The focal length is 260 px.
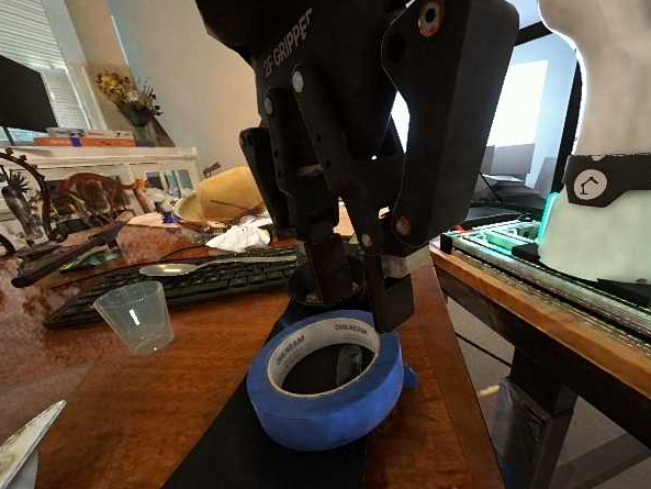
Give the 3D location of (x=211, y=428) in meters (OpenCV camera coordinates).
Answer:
(-0.068, 0.117, 0.165)

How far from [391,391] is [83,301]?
1.326ft

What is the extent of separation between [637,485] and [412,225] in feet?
4.044

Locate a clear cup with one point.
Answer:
(130, 314)

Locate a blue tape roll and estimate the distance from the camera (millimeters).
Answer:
[302, 432], 134 millimeters

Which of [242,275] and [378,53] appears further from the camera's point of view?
[242,275]

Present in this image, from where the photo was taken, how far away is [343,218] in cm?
71.8

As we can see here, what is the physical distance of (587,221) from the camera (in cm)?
26.2

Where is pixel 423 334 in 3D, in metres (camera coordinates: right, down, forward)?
(0.100, 0.090, 0.234)

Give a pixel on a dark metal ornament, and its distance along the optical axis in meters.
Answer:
(43, 252), 0.556 meters

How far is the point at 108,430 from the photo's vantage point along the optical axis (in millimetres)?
196

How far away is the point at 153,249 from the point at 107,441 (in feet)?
1.650

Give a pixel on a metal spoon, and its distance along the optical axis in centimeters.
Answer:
(181, 268), 41.3 centimeters

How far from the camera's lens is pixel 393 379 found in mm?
146

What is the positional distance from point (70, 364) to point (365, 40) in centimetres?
36.5

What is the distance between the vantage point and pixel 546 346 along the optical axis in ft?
0.970

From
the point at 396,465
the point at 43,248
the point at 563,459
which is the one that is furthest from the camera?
the point at 563,459

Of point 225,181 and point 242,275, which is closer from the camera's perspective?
point 242,275

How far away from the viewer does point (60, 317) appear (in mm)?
339

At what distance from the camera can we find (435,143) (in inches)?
2.39

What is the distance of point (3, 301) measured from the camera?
444 mm
